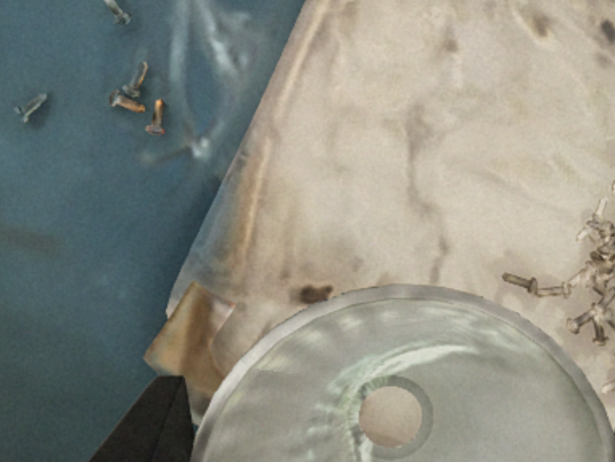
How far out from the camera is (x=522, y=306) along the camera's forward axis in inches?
8.27

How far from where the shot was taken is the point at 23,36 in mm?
209

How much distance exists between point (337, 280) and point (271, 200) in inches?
0.91

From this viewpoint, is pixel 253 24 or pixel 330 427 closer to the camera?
pixel 330 427

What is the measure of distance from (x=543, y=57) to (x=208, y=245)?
0.271 ft

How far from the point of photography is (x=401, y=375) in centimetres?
13.6

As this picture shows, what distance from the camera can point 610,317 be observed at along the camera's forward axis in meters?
0.206

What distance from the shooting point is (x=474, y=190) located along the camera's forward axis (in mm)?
206

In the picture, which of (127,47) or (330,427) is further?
(127,47)

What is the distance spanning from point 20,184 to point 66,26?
0.121 ft

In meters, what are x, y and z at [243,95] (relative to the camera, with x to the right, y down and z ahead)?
(-0.014, -0.030, 0.209)

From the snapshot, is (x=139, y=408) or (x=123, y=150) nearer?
(x=139, y=408)

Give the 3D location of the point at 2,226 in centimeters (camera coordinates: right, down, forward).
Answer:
(-6.9, -0.1, 21.7)

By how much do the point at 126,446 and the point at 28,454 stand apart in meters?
0.148

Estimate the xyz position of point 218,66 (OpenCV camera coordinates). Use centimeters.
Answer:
(-2.0, -3.6, 20.8)

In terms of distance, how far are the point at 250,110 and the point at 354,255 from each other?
40 millimetres

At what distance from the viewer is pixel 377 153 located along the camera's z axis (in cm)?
20.6

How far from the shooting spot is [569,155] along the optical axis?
20.4 cm

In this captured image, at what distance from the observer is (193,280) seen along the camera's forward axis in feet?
0.639

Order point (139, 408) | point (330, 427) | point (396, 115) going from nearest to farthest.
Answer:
point (139, 408) → point (330, 427) → point (396, 115)

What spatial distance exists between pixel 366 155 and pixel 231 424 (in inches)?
4.16

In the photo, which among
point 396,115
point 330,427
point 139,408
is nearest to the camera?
point 139,408

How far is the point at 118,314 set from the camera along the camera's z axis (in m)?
0.219
